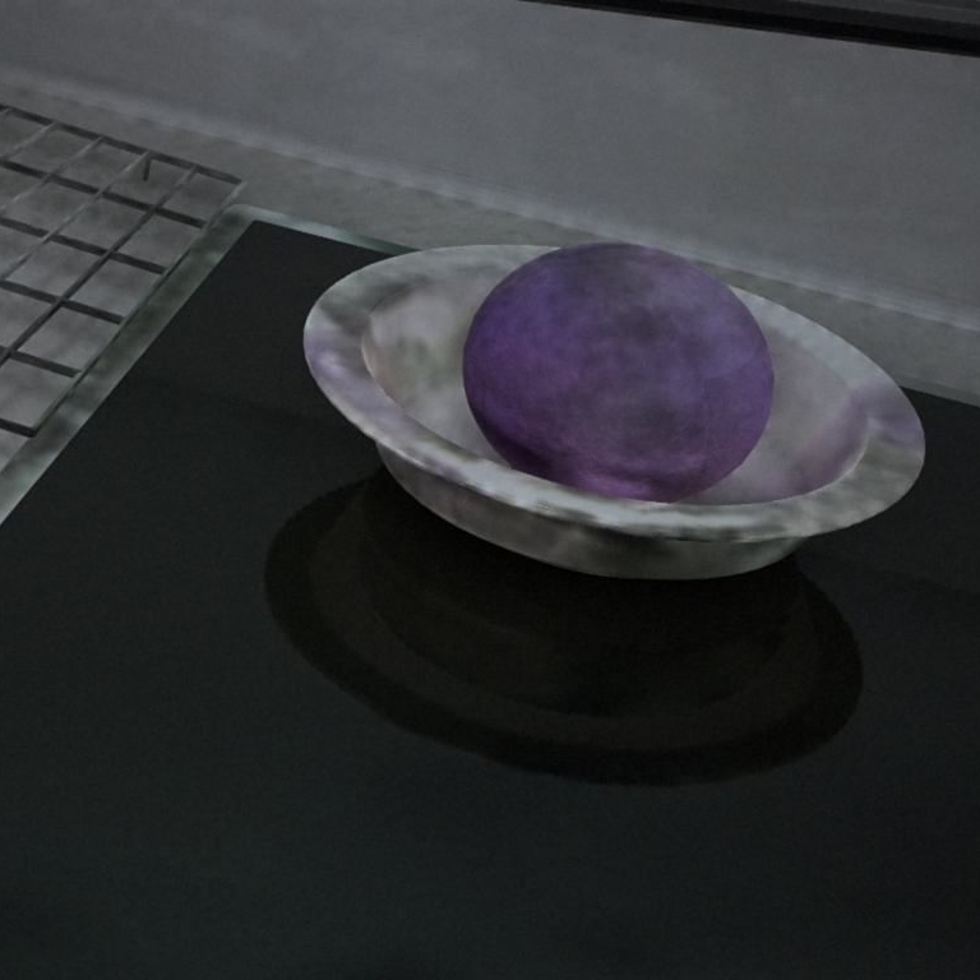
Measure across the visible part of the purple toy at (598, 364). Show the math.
Actual size ≈ 7.9 cm
Edge pixels: (467, 338), (771, 399)
Size in the image = √((771 − 467)² + (399 − 338)²) = 310 px
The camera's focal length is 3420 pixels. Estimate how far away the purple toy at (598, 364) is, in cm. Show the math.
Distance = focal length × actual size / size in the image = 3420 × 7.9 / 310 = 87.2 cm
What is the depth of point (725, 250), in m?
1.06
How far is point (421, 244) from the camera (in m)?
1.04
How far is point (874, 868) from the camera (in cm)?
76.1
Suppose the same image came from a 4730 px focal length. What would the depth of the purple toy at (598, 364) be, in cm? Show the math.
Distance = focal length × actual size / size in the image = 4730 × 7.9 / 310 = 120.5 cm
